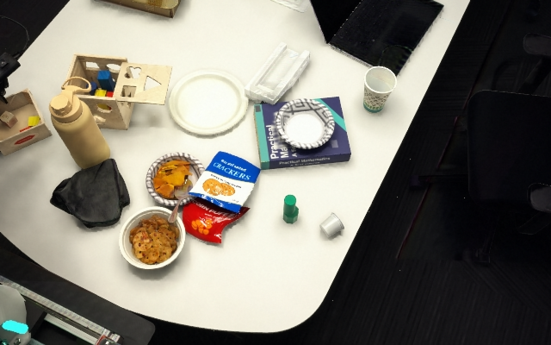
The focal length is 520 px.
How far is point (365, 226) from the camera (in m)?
2.108
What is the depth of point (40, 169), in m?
1.357
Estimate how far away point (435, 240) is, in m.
2.090
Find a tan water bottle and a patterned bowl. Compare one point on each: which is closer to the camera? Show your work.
Tan water bottle: at (83, 132), depth: about 121.9 cm
Patterned bowl: at (294, 126), depth: about 138.7 cm
Compare the depths: 121.9 < 138.7
Closer to the camera: tan water bottle
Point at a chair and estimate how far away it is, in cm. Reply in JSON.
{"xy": [495, 140], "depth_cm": 180.8}
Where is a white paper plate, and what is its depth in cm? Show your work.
Location: (222, 103)
Opposite edges: (168, 102), (247, 102)
Size in pixels = 247 - 168 = 79 px
True size: about 22.2 cm
Depth = focal length * true size / size in pixels = 520 * 22.2 / 79 = 146.1 cm
